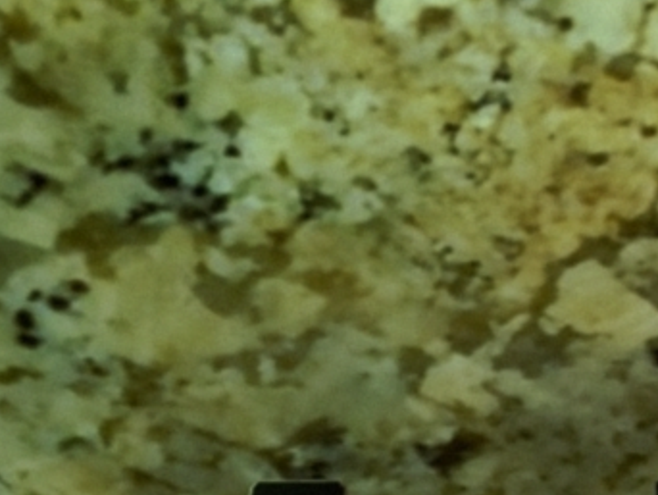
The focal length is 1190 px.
depth of the spot at (474, 133)	22 centimeters.
deeper object, the spot at (101, 482) vs the spot at (547, 301)	The spot at (101, 482).
measured depth of the spot at (362, 411)	26 centimeters.
the spot at (597, 72) depth (from camera)	20 centimeters.
estimated 3D distance, the spot at (353, 149) to the spot at (474, 133)	2 centimeters.
the spot at (118, 185) depth	23 centimeters.
the spot at (353, 149) distance from viewpoint	22 centimeters.
